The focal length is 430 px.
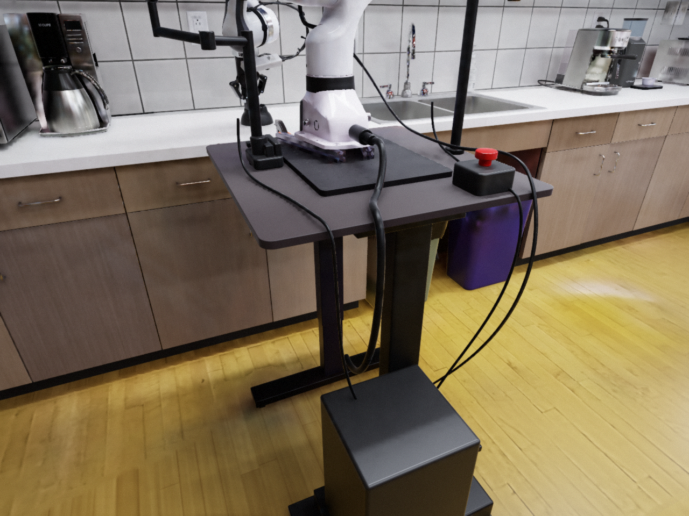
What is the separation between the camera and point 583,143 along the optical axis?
6.835 feet

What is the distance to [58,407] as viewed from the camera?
1534 mm

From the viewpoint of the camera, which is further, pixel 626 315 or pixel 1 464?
pixel 626 315

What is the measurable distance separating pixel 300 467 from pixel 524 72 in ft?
7.800

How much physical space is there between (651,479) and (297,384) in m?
1.138

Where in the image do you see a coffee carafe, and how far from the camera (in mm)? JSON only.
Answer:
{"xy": [62, 90], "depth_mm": 1386}

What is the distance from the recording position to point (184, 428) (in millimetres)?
1458

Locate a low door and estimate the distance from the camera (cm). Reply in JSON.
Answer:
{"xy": [625, 157], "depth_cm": 226.7}

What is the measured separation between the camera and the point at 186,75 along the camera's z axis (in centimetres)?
180.0

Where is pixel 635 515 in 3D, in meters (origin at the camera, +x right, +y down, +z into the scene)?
(0.811, 0.718, 1.202)

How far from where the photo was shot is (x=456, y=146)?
3.245 feet

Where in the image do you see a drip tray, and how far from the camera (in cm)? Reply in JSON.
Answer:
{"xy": [612, 90], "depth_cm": 221.3}

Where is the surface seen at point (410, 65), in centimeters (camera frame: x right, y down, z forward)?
(33.4, -97.3, 218.3)

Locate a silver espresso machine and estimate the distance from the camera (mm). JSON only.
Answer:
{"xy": [581, 43], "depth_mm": 2250}

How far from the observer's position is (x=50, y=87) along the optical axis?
4.526 ft

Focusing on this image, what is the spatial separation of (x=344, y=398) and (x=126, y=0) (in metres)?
1.653

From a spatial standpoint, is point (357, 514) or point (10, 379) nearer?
point (357, 514)

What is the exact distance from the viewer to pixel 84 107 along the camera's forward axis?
4.707 ft

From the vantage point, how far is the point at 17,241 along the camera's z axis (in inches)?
50.81

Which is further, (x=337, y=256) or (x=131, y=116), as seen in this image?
(x=131, y=116)

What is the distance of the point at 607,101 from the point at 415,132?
1552mm
